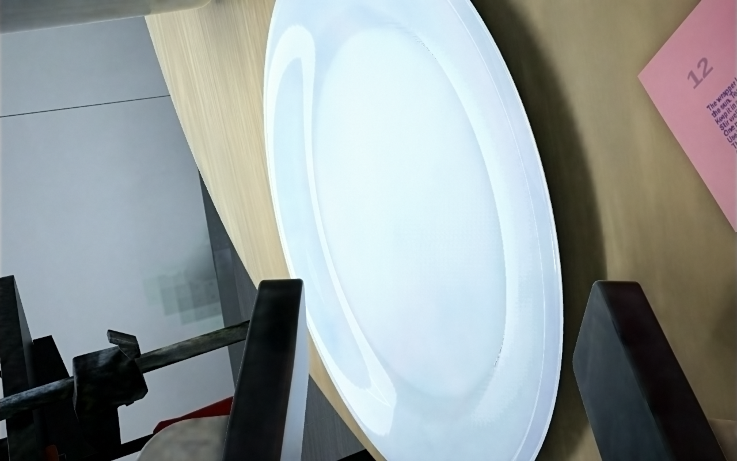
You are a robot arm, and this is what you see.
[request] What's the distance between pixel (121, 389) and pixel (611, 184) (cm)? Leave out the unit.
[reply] 38.1
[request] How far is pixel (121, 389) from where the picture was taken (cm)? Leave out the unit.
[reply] 43.3
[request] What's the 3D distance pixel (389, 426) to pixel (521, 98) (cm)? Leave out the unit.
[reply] 14.1
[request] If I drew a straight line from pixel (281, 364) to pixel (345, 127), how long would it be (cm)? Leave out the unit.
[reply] 16.3
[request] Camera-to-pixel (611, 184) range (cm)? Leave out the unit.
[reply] 13.9
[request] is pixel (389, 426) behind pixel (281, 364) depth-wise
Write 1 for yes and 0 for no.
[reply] 1
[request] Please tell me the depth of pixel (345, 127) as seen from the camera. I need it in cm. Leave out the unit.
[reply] 24.4
